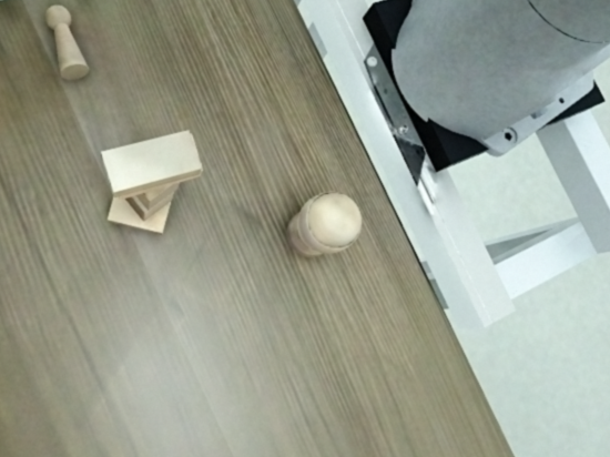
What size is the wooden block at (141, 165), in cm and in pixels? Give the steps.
True span: about 6.1 cm
Opposite edges: (106, 175), (196, 150)
Span in the image = sqrt((196 - 106)^2 + (175 - 150)^2) = 93 px
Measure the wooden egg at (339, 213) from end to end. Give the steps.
True span: about 4.0 cm
Opposite edges: (316, 238), (353, 200)
Span in the image = sqrt((353 - 316)^2 + (238 - 200)^2) = 53 px
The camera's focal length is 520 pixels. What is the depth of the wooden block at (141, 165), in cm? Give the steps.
Depth = focal length * true span / span in the image = 520 * 6.1 / 93 = 34.1 cm
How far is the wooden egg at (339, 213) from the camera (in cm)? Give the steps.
Depth = focal length * true span / span in the image = 520 * 4.0 / 53 = 39.2 cm
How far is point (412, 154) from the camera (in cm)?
50.0
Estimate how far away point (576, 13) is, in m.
0.337
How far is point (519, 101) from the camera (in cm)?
42.5
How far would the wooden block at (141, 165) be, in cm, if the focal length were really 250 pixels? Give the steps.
Depth = focal length * true span / span in the image = 250 * 6.1 / 93 = 16.4 cm
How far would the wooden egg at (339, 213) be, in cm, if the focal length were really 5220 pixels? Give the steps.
Depth = focal length * true span / span in the image = 5220 * 4.0 / 53 = 394.0 cm
